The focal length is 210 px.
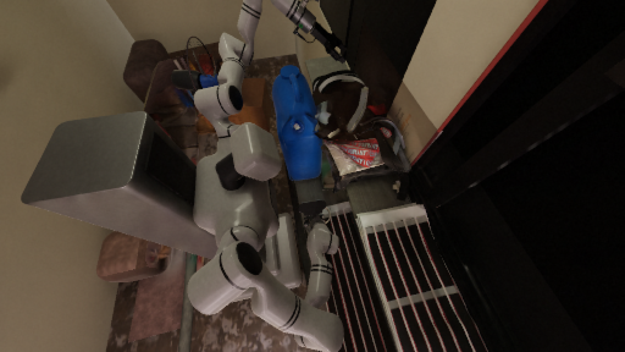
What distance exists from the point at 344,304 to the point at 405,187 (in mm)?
514

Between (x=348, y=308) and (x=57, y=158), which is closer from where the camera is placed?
(x=57, y=158)

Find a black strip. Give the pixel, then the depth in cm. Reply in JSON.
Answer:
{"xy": [358, 335], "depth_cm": 76.0}

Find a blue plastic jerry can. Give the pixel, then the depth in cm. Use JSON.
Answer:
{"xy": [296, 105], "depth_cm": 70.8}

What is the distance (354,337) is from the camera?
75.6 centimetres

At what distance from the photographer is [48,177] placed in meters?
0.328

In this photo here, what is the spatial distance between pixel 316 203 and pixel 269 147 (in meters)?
0.330

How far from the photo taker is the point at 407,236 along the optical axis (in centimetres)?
64.3

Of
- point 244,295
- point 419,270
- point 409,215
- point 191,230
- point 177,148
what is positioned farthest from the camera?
point 244,295

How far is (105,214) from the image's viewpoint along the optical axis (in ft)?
1.245

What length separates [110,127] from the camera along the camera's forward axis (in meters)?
0.378

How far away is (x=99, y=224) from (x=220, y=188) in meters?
0.228

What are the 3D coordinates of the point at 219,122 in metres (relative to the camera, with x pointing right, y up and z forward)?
(-0.262, 0.149, 0.577)

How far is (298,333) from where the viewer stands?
412 mm

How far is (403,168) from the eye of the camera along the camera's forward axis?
668 millimetres

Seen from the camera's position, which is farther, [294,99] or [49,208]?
[294,99]

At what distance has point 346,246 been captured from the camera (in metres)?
0.914

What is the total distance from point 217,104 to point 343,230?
0.713 metres

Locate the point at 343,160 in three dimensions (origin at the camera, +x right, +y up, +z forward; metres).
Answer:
(0.101, 0.049, 0.666)
